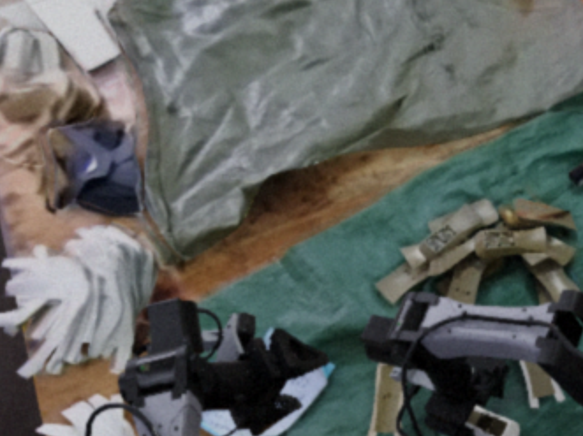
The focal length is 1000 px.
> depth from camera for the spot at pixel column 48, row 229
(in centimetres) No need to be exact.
179 cm.
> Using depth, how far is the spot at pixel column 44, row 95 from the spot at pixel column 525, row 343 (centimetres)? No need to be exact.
117 cm.
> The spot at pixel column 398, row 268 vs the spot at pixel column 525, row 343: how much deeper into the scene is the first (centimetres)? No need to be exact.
51 cm.
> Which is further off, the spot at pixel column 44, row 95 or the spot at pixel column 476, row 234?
The spot at pixel column 44, row 95.
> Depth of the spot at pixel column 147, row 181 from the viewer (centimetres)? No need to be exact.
175 cm.
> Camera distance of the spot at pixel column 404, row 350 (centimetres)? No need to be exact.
119 cm.
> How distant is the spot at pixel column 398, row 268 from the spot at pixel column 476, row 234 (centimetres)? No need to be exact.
13 cm.
